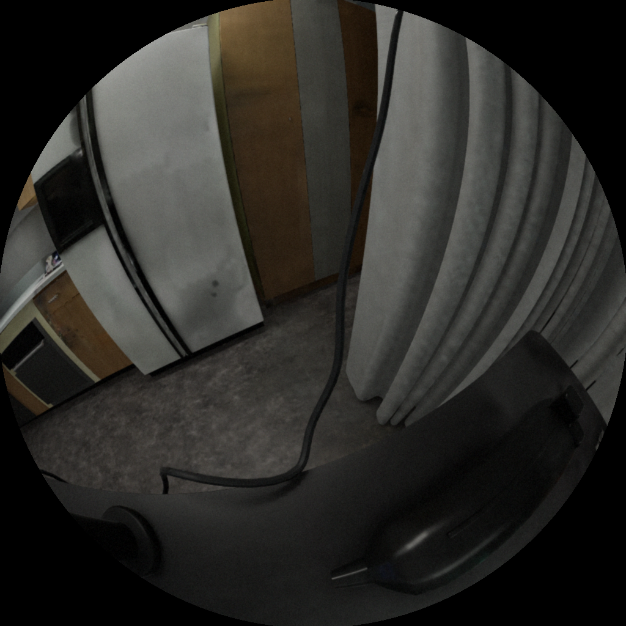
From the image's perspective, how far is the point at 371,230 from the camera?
0.548 metres

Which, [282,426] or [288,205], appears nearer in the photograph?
[282,426]

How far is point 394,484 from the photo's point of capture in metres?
0.084

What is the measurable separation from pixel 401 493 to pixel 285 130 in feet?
4.046

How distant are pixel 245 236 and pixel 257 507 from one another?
51.50 inches

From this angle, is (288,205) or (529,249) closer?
(529,249)

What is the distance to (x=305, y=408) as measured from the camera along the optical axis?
0.958m

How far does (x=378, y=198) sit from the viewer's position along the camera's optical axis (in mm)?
480

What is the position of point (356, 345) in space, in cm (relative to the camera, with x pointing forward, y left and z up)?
(83.4, -16.9, -12.6)

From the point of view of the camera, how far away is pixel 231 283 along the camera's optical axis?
3.357 feet

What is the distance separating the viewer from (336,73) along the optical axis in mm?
650

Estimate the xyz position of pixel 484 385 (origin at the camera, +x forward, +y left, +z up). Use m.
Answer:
(0.117, -0.124, -0.053)

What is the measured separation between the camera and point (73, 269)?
1.668 ft

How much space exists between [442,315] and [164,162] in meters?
1.021

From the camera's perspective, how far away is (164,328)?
944mm

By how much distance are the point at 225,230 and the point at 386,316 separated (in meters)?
0.746

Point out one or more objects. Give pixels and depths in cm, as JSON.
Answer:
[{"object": "tall wooden panel", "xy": [270, 154], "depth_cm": 84.9}]
